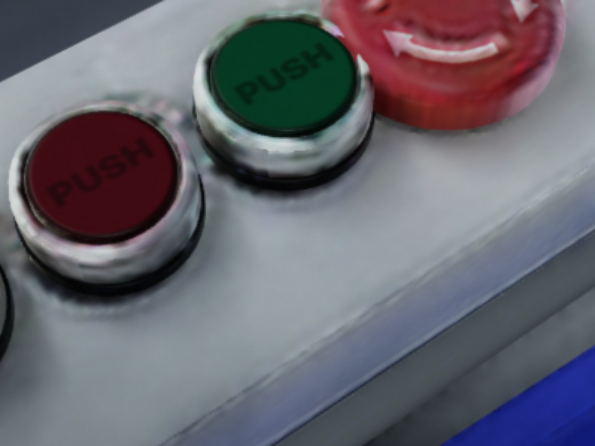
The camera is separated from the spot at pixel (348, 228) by 17.1 centimeters.
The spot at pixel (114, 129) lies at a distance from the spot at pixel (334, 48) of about 3.7 centimeters.
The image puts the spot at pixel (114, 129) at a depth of 16.7 centimeters.
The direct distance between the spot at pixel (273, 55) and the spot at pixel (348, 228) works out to 3.0 centimeters.
